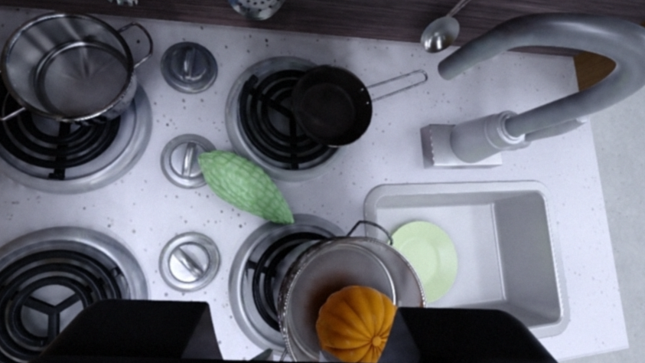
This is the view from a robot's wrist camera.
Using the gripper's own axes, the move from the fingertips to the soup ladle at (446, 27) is 14.4 cm to the right, 17.0 cm up and 22.4 cm forward.
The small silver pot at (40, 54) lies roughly 29.3 cm from the fingertips.
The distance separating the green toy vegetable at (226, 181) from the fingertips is 14.4 cm.
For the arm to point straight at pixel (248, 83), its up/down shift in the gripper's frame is 12.0 cm up.
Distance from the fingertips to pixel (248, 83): 22.9 cm.
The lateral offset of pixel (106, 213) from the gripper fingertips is 16.5 cm to the left.
